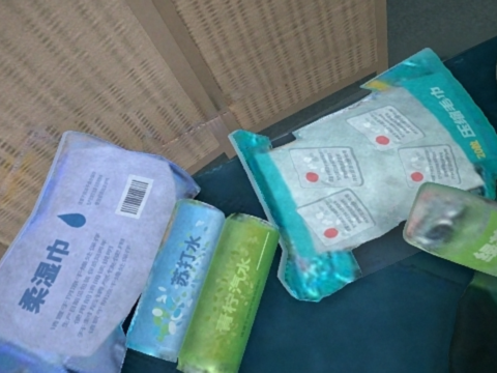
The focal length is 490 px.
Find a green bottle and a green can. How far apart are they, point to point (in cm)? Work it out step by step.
Green bottle: at (441, 220), depth ~ 37.3 cm
Green can: at (243, 249), depth ~ 43.6 cm
Gap in the image plane ~ 15.3 cm
Depth gap = 43.6 - 37.3 = 6.3 cm
Straight-line distance = sqrt(gap in the image plane**2 + depth gap**2) = sqrt(15.3**2 + 6.3**2) = 16.5 cm
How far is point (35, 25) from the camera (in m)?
0.821
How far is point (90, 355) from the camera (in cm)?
44.2
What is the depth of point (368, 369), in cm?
41.7
